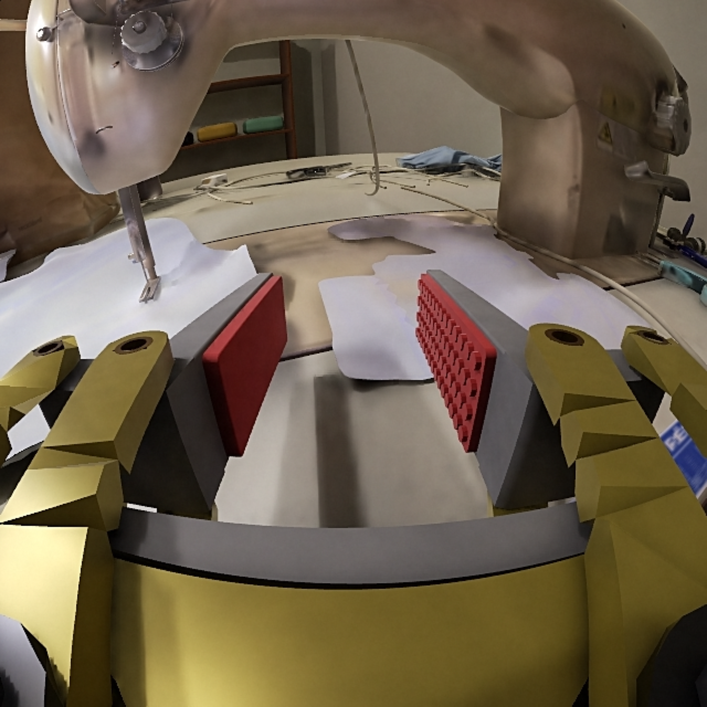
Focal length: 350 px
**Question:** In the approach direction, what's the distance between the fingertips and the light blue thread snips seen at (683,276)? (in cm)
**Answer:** 9.1 cm

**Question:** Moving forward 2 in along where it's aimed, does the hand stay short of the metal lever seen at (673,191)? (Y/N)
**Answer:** Y

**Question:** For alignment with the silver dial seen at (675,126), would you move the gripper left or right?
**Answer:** Right

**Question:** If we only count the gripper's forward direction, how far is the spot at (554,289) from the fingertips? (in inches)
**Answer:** 2.2 in

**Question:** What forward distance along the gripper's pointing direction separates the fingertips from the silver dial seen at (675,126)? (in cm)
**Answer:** 10.0 cm

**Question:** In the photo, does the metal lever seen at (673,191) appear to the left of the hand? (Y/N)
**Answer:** N

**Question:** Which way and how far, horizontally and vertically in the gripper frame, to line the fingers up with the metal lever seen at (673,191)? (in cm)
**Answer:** Right 28.7 cm / up 8.0 cm

